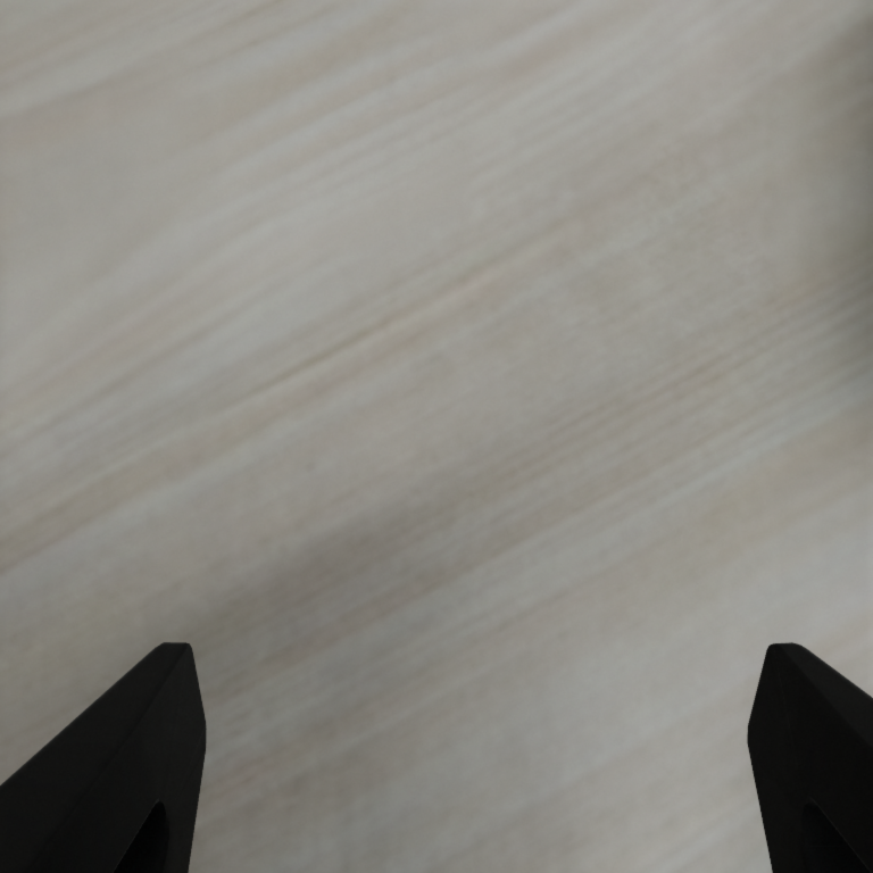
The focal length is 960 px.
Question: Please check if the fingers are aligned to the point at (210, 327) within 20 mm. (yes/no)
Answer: no

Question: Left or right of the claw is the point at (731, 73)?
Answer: Right.

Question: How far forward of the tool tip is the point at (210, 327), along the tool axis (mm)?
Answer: 86 mm ahead.

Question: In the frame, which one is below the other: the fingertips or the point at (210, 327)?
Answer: In the frame, the fingertips are below the point at (210, 327).

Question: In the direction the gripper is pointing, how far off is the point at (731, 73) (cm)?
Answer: 11.4 cm in the pointing direction.

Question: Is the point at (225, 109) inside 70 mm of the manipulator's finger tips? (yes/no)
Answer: no

